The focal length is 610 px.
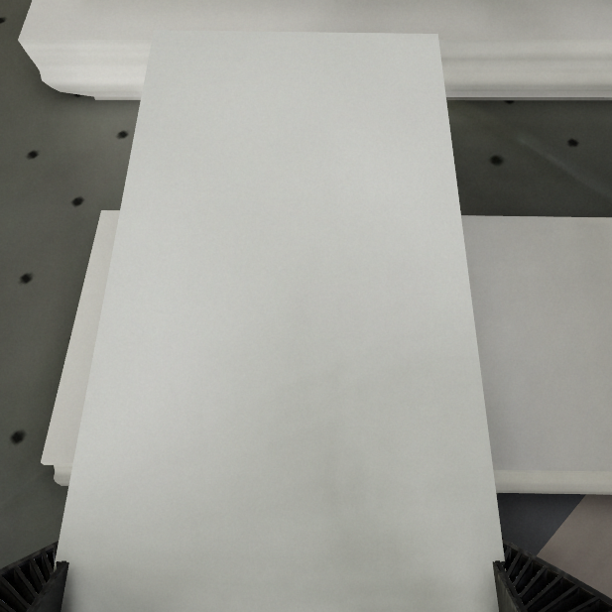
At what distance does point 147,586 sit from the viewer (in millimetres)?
133

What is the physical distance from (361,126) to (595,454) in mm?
133

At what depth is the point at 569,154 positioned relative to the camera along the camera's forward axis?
11.83 inches

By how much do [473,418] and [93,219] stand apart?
8.12 inches

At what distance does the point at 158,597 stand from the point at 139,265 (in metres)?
0.085

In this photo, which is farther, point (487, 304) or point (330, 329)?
point (487, 304)

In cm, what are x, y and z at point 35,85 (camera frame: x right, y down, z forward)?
(-14.5, -11.8, 32.6)

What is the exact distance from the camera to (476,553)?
0.136 m

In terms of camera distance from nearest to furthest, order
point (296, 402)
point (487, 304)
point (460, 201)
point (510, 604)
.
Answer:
point (510, 604), point (296, 402), point (487, 304), point (460, 201)

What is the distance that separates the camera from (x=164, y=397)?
15.3 centimetres

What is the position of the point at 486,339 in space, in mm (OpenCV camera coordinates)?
(66, 12, 221)

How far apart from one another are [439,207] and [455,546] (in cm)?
9.3

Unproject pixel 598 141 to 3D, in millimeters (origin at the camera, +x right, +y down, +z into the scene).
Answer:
(147, -83, 304)

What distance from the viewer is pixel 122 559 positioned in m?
0.136

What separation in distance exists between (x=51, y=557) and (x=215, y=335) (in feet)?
0.211

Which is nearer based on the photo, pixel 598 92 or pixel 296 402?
pixel 296 402

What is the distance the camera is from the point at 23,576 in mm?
130

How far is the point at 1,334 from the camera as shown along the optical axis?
25.8 cm

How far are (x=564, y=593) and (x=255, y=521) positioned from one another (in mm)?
67

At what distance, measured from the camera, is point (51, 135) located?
309 mm

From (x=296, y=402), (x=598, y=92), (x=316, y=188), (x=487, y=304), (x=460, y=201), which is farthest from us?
(x=598, y=92)

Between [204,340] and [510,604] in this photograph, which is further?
[204,340]

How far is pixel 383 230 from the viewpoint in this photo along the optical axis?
0.576 feet
